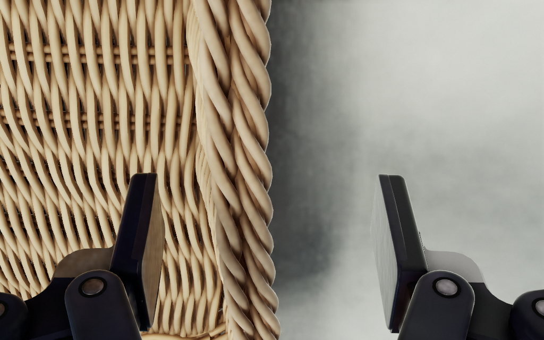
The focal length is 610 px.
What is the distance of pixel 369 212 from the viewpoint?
0.236m

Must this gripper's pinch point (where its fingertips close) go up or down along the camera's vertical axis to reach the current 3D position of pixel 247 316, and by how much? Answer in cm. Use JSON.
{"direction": "down", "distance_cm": 4.1}

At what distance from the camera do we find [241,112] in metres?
0.144

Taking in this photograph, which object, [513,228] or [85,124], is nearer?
[85,124]

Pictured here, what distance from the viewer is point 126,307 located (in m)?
0.121

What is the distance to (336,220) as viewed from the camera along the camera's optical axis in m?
0.240

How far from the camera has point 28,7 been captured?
184 mm

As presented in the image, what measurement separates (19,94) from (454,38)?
0.140 metres

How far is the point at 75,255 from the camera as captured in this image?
0.140m

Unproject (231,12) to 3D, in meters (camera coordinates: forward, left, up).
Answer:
(0.130, 0.009, 0.033)

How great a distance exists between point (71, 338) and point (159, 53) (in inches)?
3.79

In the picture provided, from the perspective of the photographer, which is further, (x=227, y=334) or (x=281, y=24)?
(x=227, y=334)

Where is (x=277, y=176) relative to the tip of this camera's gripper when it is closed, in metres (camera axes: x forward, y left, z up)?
(0.058, -0.002, 0.003)

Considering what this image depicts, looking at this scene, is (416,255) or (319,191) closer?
(416,255)

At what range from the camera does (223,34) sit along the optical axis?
13.3 cm

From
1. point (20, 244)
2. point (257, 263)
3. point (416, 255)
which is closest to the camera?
point (416, 255)

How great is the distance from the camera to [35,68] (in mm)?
196

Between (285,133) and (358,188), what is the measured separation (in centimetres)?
3.6

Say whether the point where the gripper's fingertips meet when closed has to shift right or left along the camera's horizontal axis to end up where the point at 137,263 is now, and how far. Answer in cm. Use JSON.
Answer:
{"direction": "left", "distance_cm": 2.9}

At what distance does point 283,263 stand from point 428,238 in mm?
61

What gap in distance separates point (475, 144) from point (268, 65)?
0.077m

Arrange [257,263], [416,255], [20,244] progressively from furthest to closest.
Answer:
[20,244] → [257,263] → [416,255]

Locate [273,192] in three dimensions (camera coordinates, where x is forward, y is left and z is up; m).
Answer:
(0.236, -0.001, -0.009)

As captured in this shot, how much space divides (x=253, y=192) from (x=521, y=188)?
0.374 ft

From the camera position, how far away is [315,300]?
10.63 inches

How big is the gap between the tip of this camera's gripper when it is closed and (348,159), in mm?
58

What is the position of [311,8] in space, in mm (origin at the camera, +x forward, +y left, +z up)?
(189, -12, 50)
